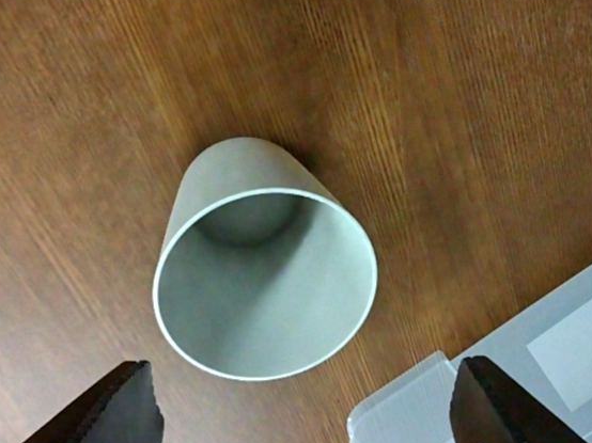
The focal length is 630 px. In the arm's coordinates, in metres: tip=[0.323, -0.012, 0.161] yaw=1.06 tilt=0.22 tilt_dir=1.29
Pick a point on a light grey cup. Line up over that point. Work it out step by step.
Light grey cup: pixel (239, 233)
Where the gripper would land: (219, 89)
Offset right in the picture ≈ 0.005 m
Offset up in the picture ≈ -0.067 m
Picture right, in the arm's axes = (cos(yaw), sin(yaw)) = (cos(1.06), sin(1.06)) = (0.489, 0.872)
Picture up, in the arm's axes = (-sin(yaw), cos(yaw)) = (-0.872, 0.489)
Move = offset right × picture right + offset up × picture up = 0.005 × (0.489, 0.872) + (-0.067) × (-0.872, 0.489) = (0.061, -0.028) m
New position = tip + move = (0.323, -0.012) + (0.061, -0.028) = (0.384, -0.040) m
Length of the move = √(0.061² + (-0.028)²) = 0.067 m
Lined up to begin with (within 0.02 m)? 0.067 ≥ 0.02, so no
